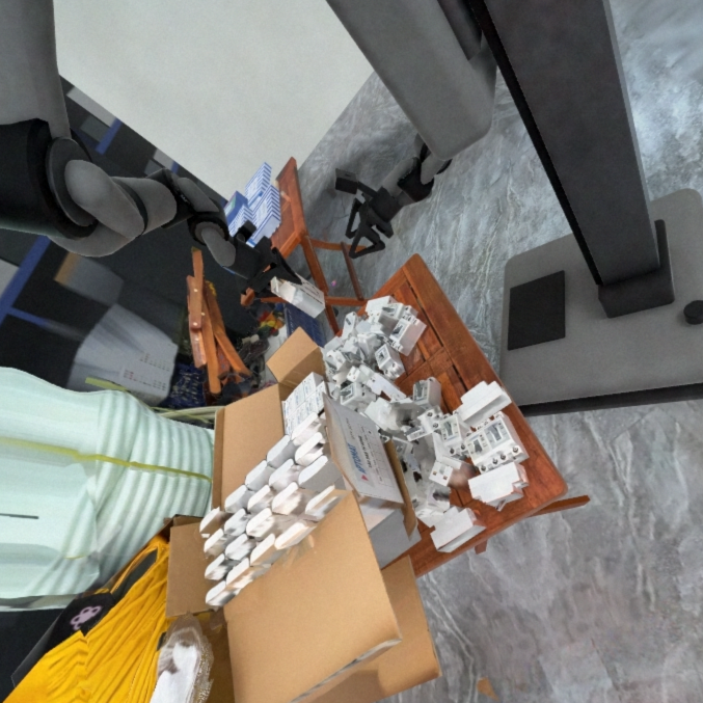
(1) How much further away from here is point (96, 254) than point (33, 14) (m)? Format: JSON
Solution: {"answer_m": 0.107}
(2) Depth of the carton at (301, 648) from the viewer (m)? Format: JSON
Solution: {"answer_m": 0.358}
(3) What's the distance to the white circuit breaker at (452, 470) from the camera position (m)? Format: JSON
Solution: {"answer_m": 0.447}
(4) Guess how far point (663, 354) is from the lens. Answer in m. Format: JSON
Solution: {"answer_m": 0.639}
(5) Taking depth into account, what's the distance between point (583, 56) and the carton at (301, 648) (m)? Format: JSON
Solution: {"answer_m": 0.743}
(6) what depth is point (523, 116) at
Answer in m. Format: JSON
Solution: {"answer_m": 0.521}
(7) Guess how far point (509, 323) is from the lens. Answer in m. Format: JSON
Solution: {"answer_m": 0.953}
